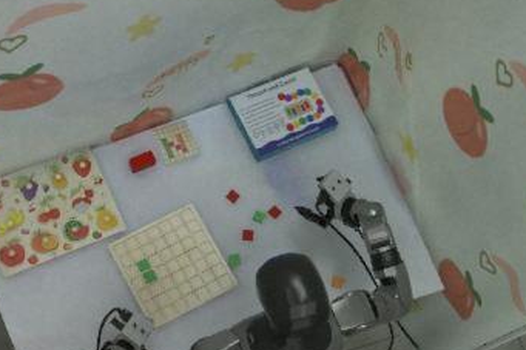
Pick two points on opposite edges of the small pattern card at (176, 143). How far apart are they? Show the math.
Actual size ≈ 9.3 cm
Opposite edges: (168, 125), (184, 160)
Apparent size = sqrt((184 - 168)^2 + (160 - 125)^2) = 38 px
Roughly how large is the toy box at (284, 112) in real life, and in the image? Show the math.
Actual size ≈ 21.7 cm
Opposite edges: (240, 131), (323, 96)
Apparent size = sqrt((323 - 240)^2 + (131 - 96)^2) = 90 px
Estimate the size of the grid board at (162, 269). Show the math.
Actual size ≈ 21.6 cm
Opposite edges: (129, 287), (214, 243)
Apparent size = sqrt((214 - 129)^2 + (287 - 243)^2) = 96 px
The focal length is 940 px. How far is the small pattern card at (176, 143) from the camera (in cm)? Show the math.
Distance from the camera = focal length * actual size / apparent size = 940 * 9.3 / 38 = 230.1 cm
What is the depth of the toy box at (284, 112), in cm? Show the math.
Distance from the camera = focal length * actual size / apparent size = 940 * 21.7 / 90 = 226.6 cm
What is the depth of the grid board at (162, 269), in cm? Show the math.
Distance from the camera = focal length * actual size / apparent size = 940 * 21.6 / 96 = 211.5 cm
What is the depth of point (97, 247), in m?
2.08
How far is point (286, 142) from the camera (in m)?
2.16
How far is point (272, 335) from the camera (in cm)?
169.1
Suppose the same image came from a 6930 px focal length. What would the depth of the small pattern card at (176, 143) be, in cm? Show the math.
Distance from the camera = focal length * actual size / apparent size = 6930 * 9.3 / 38 = 1696.0 cm
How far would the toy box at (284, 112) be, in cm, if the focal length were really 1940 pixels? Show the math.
Distance from the camera = focal length * actual size / apparent size = 1940 * 21.7 / 90 = 467.8 cm
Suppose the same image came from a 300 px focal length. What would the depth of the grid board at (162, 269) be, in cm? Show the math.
Distance from the camera = focal length * actual size / apparent size = 300 * 21.6 / 96 = 67.5 cm
